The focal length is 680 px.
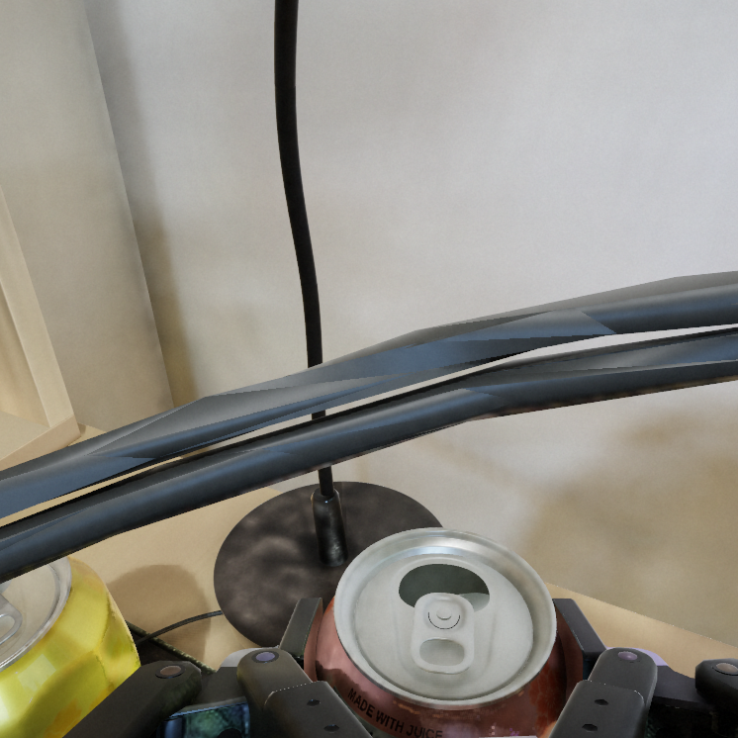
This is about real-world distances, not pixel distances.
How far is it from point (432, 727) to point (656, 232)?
51.0 cm

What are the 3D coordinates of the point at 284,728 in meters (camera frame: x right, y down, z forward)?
(-0.014, 0.060, 0.113)

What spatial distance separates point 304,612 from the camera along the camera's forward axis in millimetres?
176

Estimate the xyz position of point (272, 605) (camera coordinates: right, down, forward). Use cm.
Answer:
(-4.5, 11.2, 32.2)

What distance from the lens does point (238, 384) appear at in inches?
35.38

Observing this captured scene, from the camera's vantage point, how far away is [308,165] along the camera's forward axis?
27.51 inches

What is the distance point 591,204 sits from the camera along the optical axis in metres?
0.576

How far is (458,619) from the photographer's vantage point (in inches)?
6.49

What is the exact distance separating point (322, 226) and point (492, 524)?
39.0cm

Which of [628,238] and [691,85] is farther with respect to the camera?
[628,238]

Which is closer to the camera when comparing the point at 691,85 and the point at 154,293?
the point at 691,85

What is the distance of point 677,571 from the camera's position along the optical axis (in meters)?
0.696

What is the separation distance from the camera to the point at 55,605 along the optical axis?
0.202 metres

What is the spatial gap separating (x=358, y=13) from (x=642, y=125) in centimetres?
26.2

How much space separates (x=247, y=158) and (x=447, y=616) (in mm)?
649

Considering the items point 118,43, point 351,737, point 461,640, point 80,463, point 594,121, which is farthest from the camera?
point 118,43

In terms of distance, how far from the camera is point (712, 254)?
546 mm

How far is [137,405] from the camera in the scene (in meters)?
0.924

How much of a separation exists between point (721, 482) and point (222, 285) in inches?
23.07

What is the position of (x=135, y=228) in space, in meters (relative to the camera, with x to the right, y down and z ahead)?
(-0.286, -0.172, 0.862)

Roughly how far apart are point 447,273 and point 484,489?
25.8 centimetres

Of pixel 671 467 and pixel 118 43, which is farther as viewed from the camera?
pixel 118 43

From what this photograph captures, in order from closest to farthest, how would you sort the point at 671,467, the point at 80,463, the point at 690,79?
1. the point at 80,463
2. the point at 690,79
3. the point at 671,467
